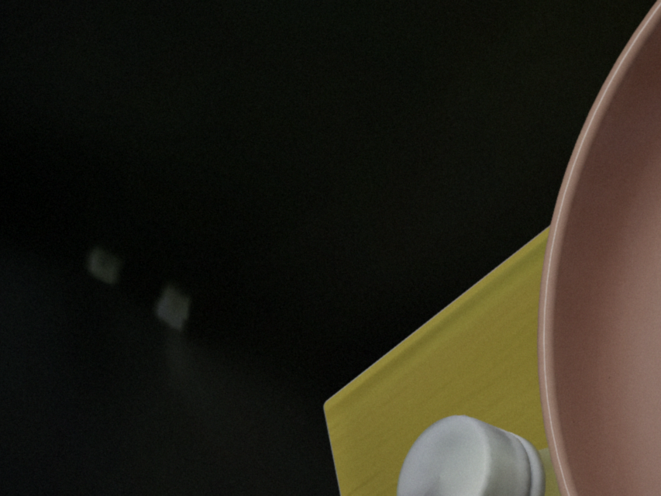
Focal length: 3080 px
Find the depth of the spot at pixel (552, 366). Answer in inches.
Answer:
About 22 in
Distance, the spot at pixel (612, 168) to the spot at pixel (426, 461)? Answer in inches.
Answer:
About 6 in
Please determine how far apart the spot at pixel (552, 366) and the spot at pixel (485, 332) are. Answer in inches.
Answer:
About 19 in
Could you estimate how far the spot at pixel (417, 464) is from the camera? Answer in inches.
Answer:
About 28 in
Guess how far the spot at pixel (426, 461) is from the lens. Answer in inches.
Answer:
About 28 in
